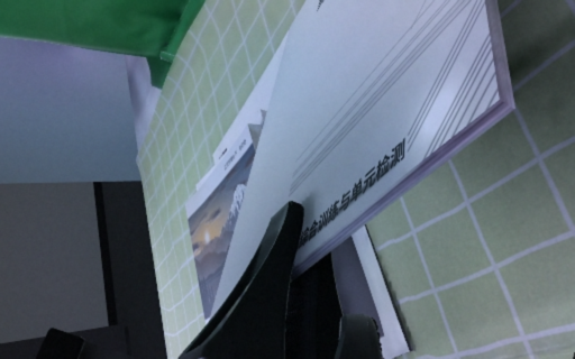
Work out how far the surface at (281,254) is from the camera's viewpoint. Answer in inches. I'd say 7.2 inches.
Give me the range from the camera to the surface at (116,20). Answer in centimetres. Approximately 63.5 centimetres.
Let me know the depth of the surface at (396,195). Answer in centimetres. Maybe 14.2 centimetres.
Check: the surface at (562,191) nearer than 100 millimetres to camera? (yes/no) No
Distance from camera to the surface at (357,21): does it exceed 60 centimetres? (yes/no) No
